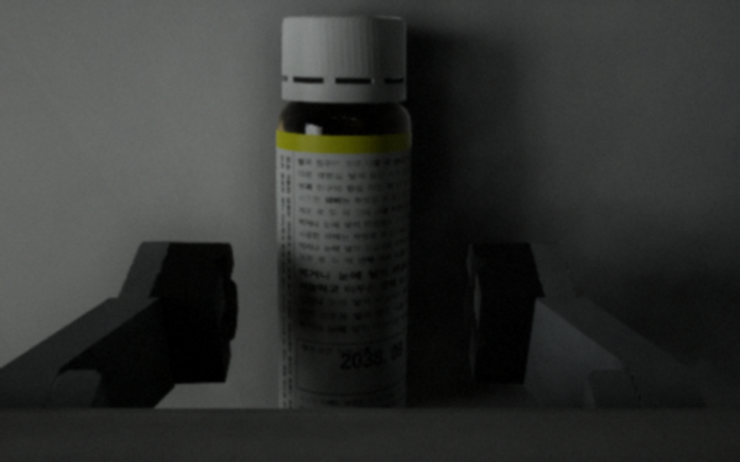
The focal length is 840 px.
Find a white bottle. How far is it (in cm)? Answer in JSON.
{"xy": [325, 348], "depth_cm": 14.3}
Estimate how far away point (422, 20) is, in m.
0.15
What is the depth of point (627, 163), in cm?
16.0
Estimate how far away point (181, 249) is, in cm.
13.5
